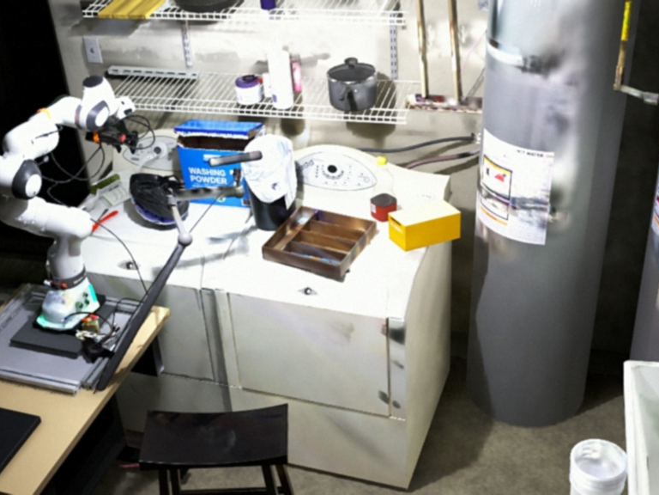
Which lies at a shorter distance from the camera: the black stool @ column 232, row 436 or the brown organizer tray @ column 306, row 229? I'd say the black stool.
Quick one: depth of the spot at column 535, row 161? 3.30 m, roughly.
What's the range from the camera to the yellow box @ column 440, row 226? 3.39 m.
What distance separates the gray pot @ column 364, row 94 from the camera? It's roughly 3.57 m from the lens.
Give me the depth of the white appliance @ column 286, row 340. Depth: 3.44 m.
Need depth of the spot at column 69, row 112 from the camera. It's roughly 3.16 m from the lens.
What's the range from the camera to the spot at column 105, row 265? Its depth is about 3.56 m.
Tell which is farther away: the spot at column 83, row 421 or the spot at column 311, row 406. My answer is the spot at column 311, row 406.
